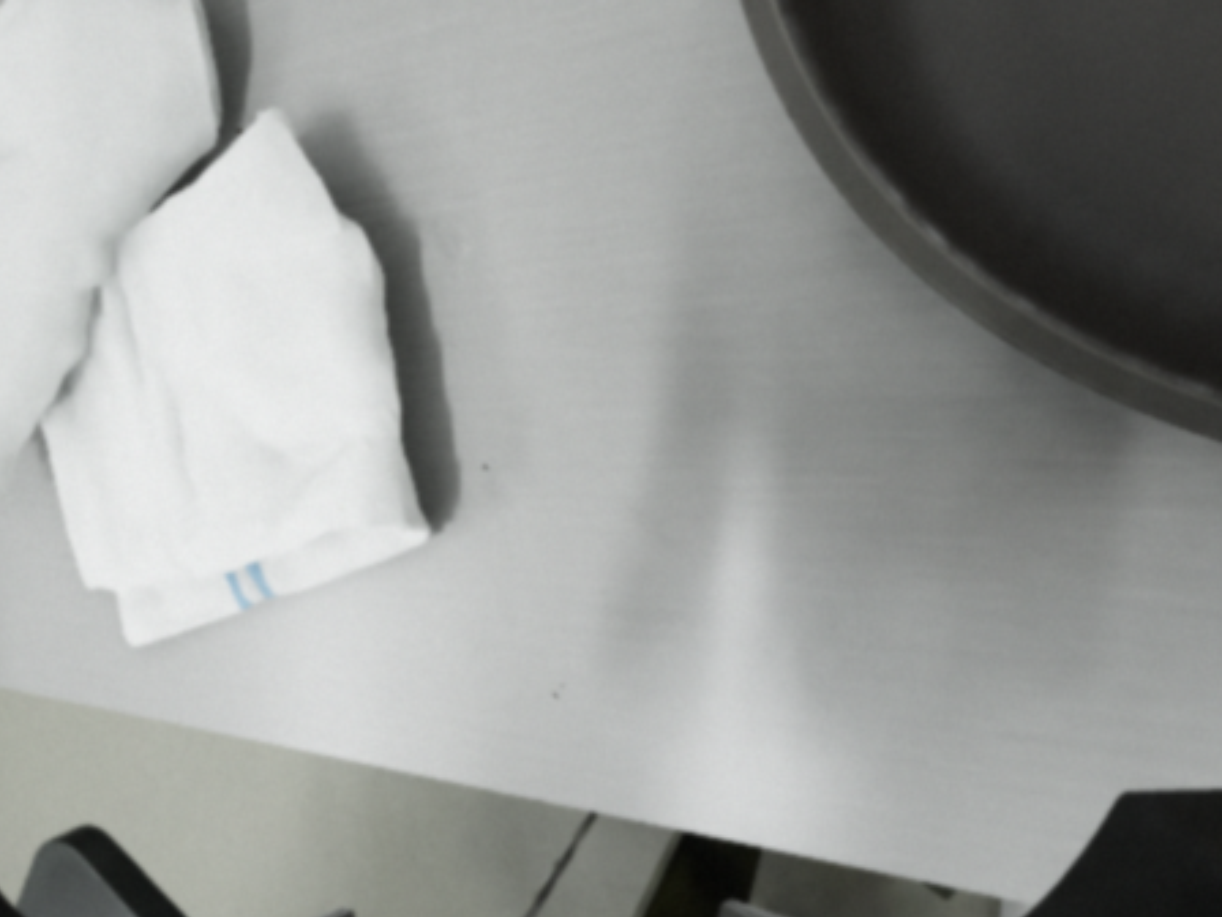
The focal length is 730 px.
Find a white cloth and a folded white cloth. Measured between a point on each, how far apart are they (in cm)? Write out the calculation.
White cloth: at (53, 156), depth ~ 25.4 cm
Folded white cloth: at (184, 459), depth ~ 29.5 cm
Difference in the image plane ~ 10.4 cm
Depth difference = 29.5 - 25.4 = 4.1 cm
Total distance = sqrt(difference in the image plane**2 + depth difference**2) = sqrt(10.4**2 + 4.1**2) = 11.2 cm
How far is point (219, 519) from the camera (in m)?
0.28
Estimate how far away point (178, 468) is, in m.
0.29
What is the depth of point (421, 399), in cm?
26.7
